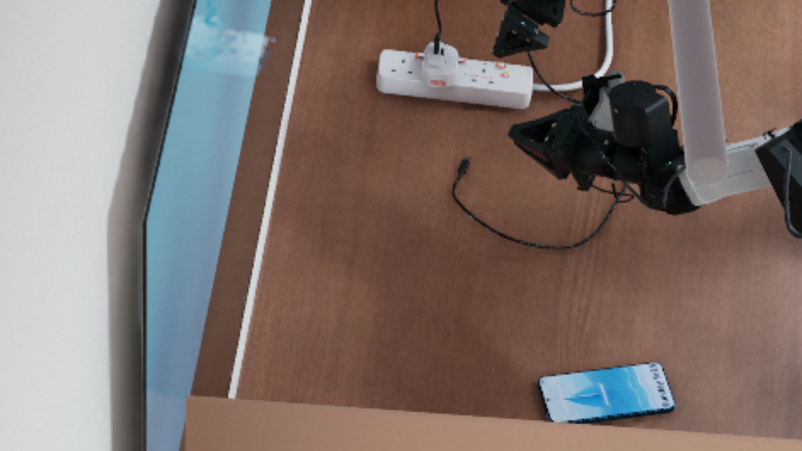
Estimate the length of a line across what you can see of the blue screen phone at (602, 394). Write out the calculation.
Real span ≈ 15.9 cm
Endpoints: (543, 402), (670, 386)
Span in the image = √((670 − 543)² + (402 − 386)²) = 128 px
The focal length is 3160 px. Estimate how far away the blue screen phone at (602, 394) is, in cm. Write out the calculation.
Depth = focal length × real span / span in the image = 3160 × 15.9 / 128 = 392.5 cm
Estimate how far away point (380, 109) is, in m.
4.142
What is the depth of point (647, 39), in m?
4.263
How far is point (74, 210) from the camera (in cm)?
219.4
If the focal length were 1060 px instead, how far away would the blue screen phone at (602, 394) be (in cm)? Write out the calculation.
Depth = focal length × real span / span in the image = 1060 × 15.9 / 128 = 131.7 cm
